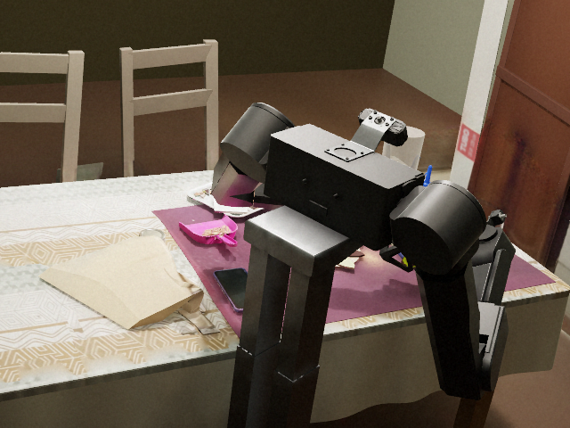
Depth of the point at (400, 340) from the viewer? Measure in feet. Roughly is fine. 6
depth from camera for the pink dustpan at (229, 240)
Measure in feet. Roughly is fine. 7
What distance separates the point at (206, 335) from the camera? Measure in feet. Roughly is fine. 6
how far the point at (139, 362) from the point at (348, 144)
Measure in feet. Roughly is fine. 2
